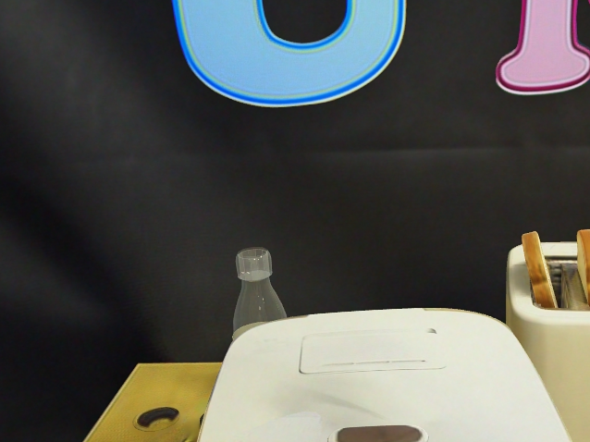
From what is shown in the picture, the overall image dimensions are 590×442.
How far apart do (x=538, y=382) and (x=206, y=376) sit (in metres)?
0.54

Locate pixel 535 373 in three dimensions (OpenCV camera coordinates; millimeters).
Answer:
(169, 107, 548)

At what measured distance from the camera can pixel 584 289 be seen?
753 mm

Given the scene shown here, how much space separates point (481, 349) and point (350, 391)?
0.12m

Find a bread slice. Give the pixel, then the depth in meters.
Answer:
(589, 279), 0.725 meters

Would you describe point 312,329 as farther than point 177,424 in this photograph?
No

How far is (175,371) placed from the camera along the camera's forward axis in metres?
1.01

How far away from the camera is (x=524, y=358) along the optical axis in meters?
0.57

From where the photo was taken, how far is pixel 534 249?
0.75 m

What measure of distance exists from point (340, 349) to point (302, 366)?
38 mm

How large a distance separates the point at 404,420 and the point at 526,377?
106 millimetres

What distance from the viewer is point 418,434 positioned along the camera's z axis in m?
0.47

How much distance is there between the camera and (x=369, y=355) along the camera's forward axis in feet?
1.90

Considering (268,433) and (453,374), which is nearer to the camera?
(268,433)

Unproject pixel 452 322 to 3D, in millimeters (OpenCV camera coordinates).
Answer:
(128, 83, 635)

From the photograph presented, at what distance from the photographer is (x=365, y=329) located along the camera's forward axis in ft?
2.07

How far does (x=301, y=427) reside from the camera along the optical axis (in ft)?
1.62

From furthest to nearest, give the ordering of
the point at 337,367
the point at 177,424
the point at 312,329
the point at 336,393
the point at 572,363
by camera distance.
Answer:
the point at 177,424 → the point at 572,363 → the point at 312,329 → the point at 337,367 → the point at 336,393
